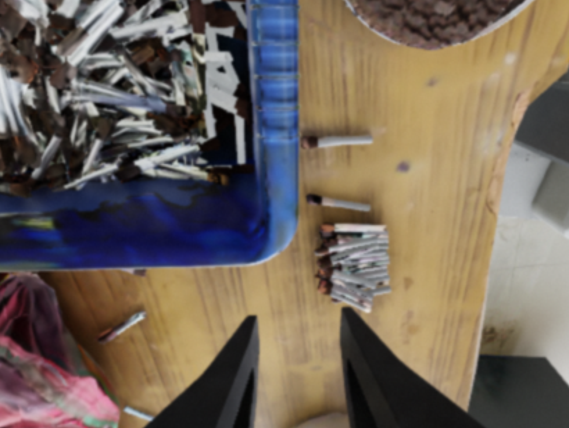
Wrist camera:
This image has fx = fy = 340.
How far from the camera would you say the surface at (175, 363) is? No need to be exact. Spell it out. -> Twenty-five centimetres
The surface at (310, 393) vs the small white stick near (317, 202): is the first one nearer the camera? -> Nope
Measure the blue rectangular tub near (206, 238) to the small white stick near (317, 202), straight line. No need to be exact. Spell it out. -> Eight centimetres
